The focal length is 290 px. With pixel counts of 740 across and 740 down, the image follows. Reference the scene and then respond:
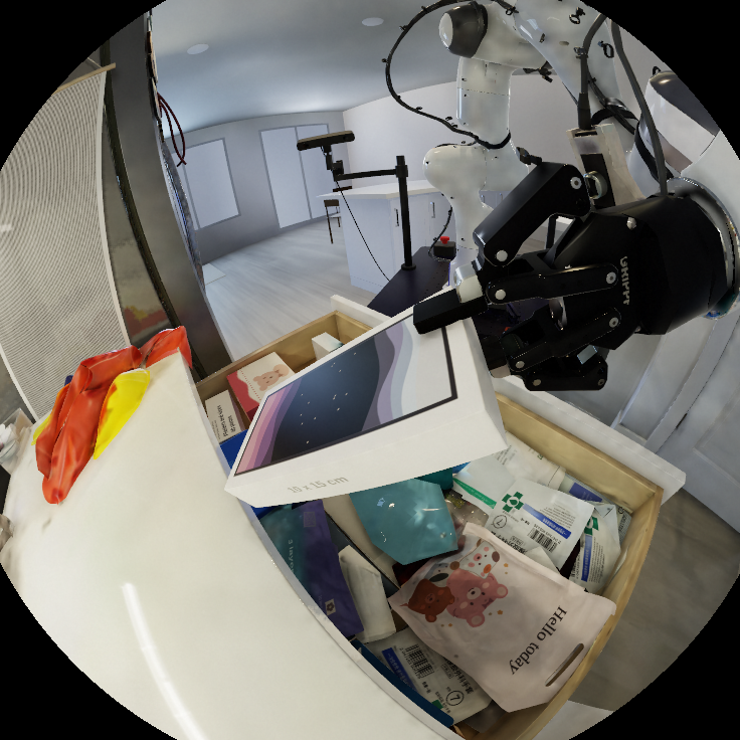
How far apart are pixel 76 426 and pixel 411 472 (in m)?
0.425

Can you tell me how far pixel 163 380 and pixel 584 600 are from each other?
0.589 metres

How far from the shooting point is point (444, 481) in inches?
13.91

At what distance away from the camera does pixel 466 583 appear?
22.3 cm

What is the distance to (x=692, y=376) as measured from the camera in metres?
0.621

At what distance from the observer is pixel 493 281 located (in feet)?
0.387

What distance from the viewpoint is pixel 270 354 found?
0.591m

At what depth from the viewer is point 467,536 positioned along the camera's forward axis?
10.88 inches

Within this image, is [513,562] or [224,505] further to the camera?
[513,562]

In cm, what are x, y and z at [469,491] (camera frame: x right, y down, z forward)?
(13.0, 16.0, 34.6)

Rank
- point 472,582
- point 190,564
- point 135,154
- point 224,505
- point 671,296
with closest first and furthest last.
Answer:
1. point 671,296
2. point 190,564
3. point 224,505
4. point 472,582
5. point 135,154

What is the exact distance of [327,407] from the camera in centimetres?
15.7

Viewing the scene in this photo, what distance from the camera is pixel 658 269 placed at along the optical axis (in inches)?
3.12

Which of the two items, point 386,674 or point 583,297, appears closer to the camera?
point 583,297

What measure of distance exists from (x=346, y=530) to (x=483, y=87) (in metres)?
0.767

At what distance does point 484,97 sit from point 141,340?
2.681 ft

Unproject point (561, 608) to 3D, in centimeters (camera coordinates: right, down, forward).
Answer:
(18.8, 23.7, 17.2)

